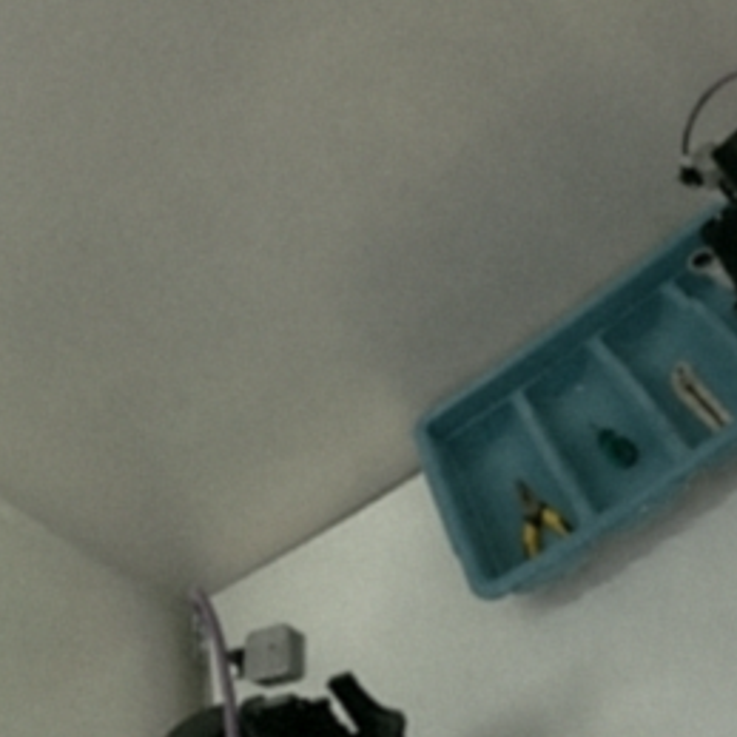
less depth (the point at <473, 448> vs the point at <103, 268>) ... The point at <103, 268>
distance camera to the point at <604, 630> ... 69.0 cm
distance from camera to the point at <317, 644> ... 89.8 cm
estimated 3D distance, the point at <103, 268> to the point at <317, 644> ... 55.1 cm
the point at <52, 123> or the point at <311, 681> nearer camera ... The point at <52, 123>
